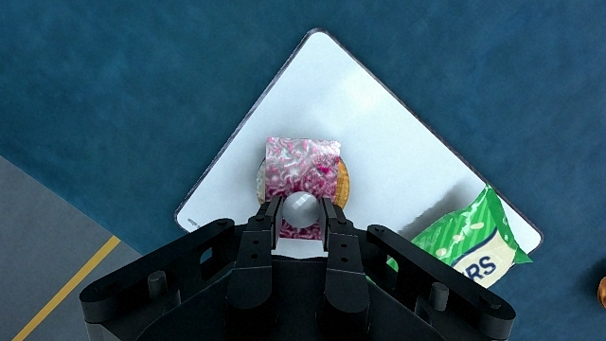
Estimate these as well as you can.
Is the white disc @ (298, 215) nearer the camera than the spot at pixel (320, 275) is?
no
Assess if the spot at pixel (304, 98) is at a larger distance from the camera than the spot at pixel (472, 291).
yes
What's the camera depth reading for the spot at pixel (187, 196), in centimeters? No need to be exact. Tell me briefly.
The spot at pixel (187, 196) has a depth from the camera of 20 centimeters.
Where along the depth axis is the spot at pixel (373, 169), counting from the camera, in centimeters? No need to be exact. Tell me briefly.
From the viewpoint of this photo, the spot at pixel (373, 169) is 19 centimeters away.
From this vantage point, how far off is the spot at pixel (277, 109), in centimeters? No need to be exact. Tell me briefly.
The z-distance from the camera to the spot at pixel (277, 109) is 18 centimeters.
